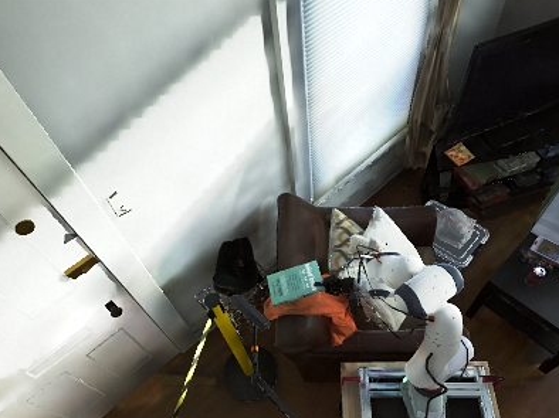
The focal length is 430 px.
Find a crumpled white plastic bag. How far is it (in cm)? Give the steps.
Position in the image: (463, 226)
Edge pixels: (445, 242), (461, 211)
Size in pixels = √((461 - 445)² + (242 - 211)²) = 35 px
Actual size ≈ 21.9 cm
Distance = focal length × actual size / size in pixels = 430 × 21.9 / 35 = 269.1 cm
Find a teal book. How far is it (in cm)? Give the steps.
Position in the image: (288, 281)
Edge pixels: (269, 291), (320, 275)
Size in pixels = √((320 - 269)² + (291 - 275)²) = 53 px
Actual size ≈ 23.5 cm
Distance = focal length × actual size / size in pixels = 430 × 23.5 / 53 = 190.7 cm
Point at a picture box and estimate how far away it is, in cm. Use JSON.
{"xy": [546, 250], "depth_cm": 237.6}
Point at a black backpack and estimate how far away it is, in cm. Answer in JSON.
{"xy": [236, 262], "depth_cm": 215.4}
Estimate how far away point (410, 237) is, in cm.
246.8
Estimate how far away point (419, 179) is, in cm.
337.4
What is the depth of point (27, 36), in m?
1.13
